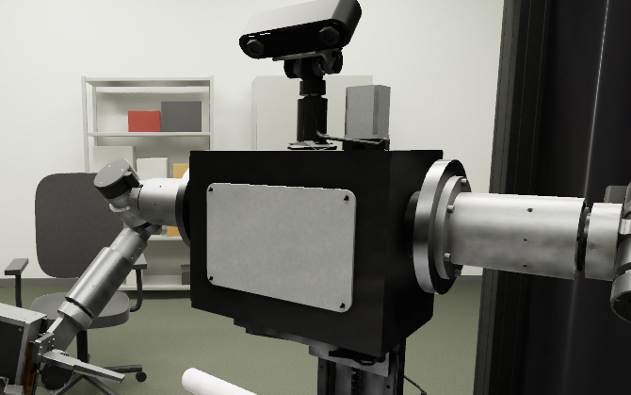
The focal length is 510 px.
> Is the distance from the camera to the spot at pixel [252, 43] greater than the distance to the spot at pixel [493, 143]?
No.
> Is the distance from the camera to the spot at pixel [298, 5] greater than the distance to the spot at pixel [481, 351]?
No.
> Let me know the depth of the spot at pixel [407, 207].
62.6 centimeters.
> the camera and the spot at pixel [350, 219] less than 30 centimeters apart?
No.
